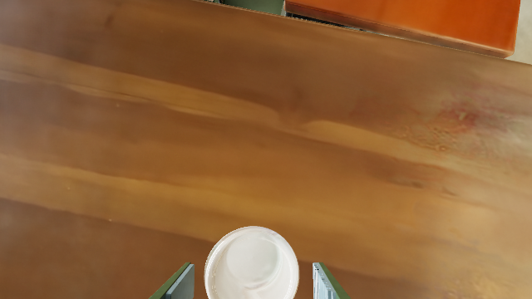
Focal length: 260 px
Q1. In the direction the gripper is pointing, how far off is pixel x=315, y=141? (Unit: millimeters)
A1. Approximately 56 mm.

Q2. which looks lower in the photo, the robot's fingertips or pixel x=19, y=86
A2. In the photo, the robot's fingertips appear lower than pixel x=19, y=86.

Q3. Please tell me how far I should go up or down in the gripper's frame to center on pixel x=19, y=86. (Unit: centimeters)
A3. You'd move 16.1 cm up.

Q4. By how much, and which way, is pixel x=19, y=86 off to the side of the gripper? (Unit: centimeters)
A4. 23.5 cm to the left or so.

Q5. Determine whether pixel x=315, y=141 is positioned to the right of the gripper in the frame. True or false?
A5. True

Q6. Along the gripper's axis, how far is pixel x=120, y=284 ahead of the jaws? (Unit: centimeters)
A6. Close to 5.6 cm.

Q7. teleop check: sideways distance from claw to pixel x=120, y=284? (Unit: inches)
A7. About 5.0 in to the left.

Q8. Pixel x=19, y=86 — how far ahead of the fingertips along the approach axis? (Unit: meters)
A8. That'd be 0.056 m.

